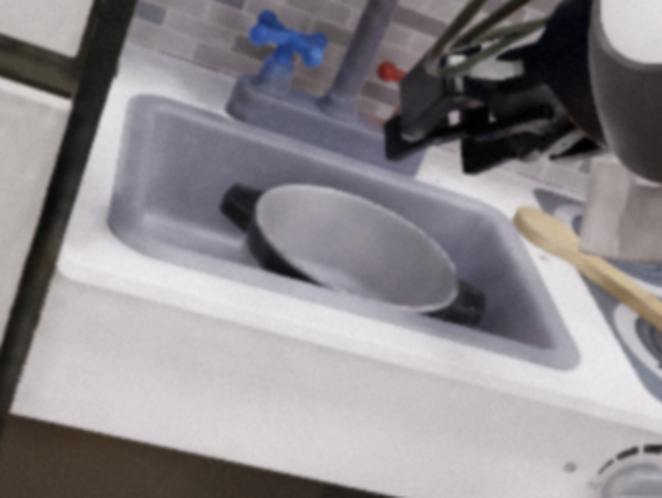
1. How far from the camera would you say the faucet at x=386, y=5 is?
The depth of the faucet at x=386, y=5 is 0.631 m.
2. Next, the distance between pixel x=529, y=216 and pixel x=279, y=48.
From pixel x=529, y=216 to pixel x=279, y=48 it is 0.193 m.
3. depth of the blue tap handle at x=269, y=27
The depth of the blue tap handle at x=269, y=27 is 0.652 m.
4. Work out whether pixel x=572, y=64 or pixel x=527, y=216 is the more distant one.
Between pixel x=572, y=64 and pixel x=527, y=216, the one lying at greater depth is pixel x=527, y=216.
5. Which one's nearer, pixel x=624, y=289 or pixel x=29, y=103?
Looking at pixel x=624, y=289 and pixel x=29, y=103, what sits nearer the lens is pixel x=29, y=103.
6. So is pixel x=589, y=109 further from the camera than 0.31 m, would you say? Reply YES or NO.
YES
